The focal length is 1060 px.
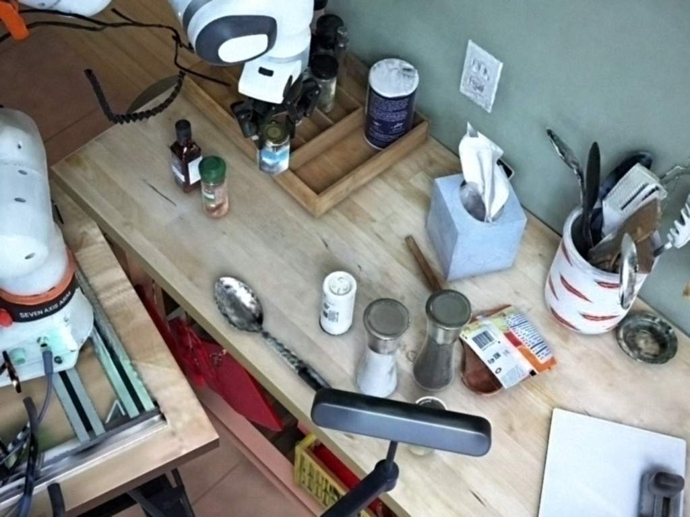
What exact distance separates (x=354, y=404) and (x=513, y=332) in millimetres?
651

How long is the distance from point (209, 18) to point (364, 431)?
61.1cm

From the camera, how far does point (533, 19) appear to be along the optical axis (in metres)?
1.51

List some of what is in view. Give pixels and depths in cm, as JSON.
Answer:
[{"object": "small white shaker", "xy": [337, 325], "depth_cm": 160.3}, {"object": "spoon", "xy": [237, 309], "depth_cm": 163.2}, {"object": "salt grinder", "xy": [372, 371], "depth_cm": 151.8}, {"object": "dark canister", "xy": [393, 103], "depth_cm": 172.2}, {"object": "dark pepper grinder", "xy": [438, 370], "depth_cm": 154.3}]

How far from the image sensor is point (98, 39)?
3.20 meters

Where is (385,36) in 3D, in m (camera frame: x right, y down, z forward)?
(0.068, -0.377, 1.794)

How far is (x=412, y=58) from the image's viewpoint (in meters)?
1.77

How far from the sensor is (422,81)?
1789mm

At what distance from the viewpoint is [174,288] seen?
1.66m

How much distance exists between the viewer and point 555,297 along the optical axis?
1.63 meters

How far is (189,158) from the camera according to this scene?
5.550ft

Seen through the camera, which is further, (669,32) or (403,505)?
(403,505)

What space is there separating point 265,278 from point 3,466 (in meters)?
0.48

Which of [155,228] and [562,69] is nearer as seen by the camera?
[562,69]

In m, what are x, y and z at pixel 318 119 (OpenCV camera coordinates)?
(-0.046, -0.241, 1.829)

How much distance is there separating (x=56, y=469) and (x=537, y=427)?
705mm

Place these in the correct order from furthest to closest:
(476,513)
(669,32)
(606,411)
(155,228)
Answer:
(155,228) > (606,411) > (476,513) > (669,32)

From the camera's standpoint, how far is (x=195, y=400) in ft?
5.42
